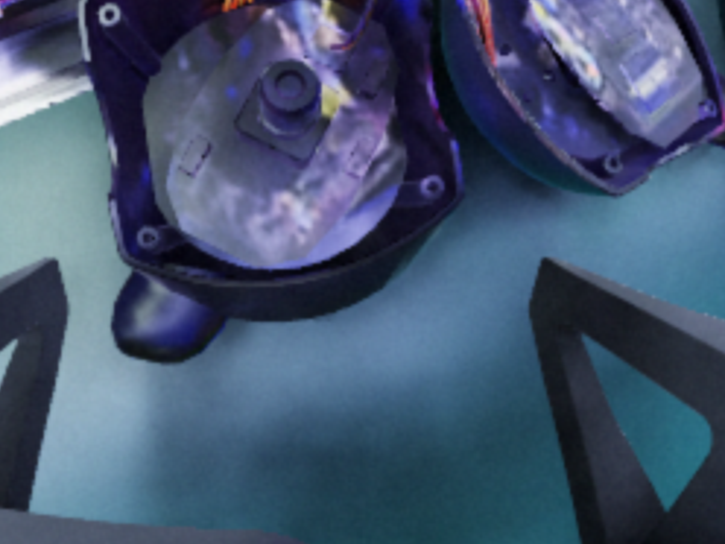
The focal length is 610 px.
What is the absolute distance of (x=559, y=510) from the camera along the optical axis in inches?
6.66

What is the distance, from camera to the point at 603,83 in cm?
14.5

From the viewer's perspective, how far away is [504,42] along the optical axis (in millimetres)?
154

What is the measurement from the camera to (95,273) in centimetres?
15.3

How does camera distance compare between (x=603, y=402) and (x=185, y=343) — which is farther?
(x=185, y=343)

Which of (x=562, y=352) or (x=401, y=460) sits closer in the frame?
(x=562, y=352)

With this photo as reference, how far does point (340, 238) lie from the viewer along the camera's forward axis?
0.477ft

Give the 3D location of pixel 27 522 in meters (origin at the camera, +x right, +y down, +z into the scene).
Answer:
(-0.025, 0.020, 0.039)

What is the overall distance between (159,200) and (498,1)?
0.344 feet

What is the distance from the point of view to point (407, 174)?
0.15 m

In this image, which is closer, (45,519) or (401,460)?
(45,519)

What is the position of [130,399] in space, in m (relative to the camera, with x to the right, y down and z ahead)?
(-0.061, 0.035, 0.153)

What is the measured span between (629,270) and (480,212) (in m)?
0.05

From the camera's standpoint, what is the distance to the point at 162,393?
0.508 feet

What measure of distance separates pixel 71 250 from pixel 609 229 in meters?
0.15

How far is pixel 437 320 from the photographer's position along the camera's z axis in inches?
6.53

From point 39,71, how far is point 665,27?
0.17 metres
